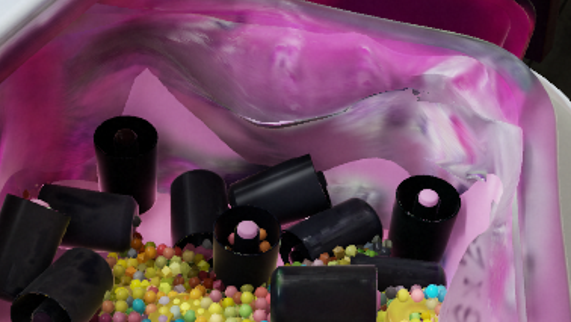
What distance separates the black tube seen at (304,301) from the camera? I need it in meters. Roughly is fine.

0.43

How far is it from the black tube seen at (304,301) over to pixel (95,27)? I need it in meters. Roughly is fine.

0.16

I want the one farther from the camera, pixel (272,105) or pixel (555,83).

pixel (555,83)

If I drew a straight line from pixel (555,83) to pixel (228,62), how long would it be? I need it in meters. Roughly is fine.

1.02

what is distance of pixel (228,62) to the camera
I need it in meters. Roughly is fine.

0.47

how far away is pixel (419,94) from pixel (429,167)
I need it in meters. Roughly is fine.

0.04

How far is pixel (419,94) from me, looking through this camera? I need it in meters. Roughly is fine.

0.47

